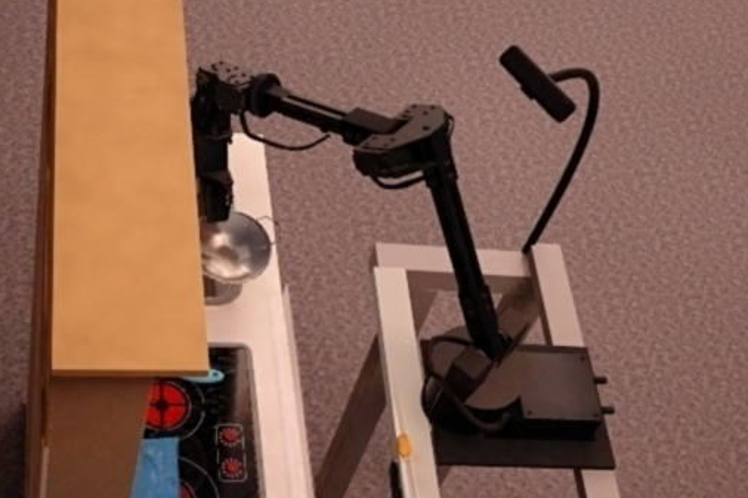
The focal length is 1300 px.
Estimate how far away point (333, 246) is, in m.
2.45
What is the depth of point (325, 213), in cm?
249.5
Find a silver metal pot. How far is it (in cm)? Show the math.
Position in the image: (223, 262)
Edges: (240, 211), (240, 283)
Span in the image = 283 - 211 = 72 px
True span ~ 8.8 cm
Depth = focal length * true span / span in the image = 1300 * 8.8 / 72 = 158.9 cm
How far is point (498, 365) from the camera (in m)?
1.42
